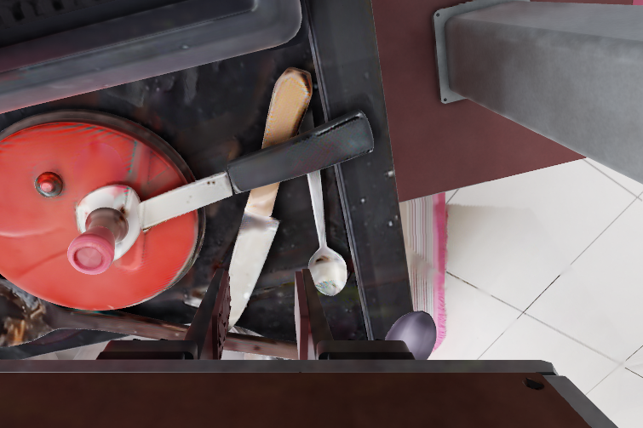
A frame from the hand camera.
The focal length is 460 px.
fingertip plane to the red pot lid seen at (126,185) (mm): 123
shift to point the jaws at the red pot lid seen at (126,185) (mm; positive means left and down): [+99, -24]
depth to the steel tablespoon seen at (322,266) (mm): 397
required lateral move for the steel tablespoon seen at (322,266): right
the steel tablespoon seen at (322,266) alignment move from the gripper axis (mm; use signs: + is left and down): [-47, +61]
